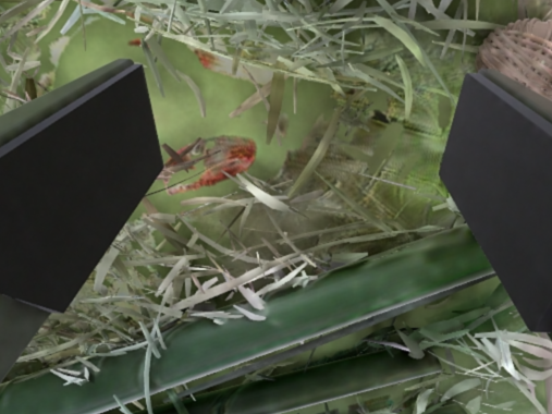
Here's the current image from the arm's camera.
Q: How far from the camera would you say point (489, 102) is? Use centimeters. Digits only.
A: 7.1
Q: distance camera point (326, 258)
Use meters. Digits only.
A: 0.223
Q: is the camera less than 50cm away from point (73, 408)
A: Yes
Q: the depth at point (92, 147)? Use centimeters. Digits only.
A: 6.9
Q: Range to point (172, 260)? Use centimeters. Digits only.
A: 19.8
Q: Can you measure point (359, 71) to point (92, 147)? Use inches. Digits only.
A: 5.0
